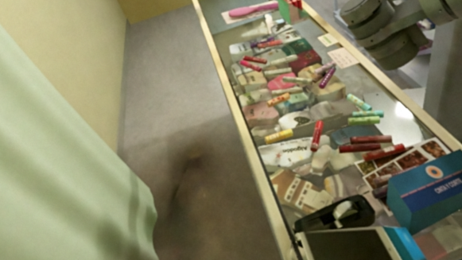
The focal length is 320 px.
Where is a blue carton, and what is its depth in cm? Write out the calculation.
Pixel: (457, 187)
Endpoints: (425, 163), (453, 213)
Size in pixels = √((453 − 425)² + (213 − 163)²) = 57 px
Physical size ≈ 9.6 cm
Depth = focal length × physical size ÷ size in pixels = 320 × 9.6 ÷ 57 = 53.9 cm
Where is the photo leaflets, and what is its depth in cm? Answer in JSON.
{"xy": [436, 152], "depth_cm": 66.2}
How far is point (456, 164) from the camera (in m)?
0.56
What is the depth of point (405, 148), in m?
0.69
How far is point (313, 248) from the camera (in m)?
0.54
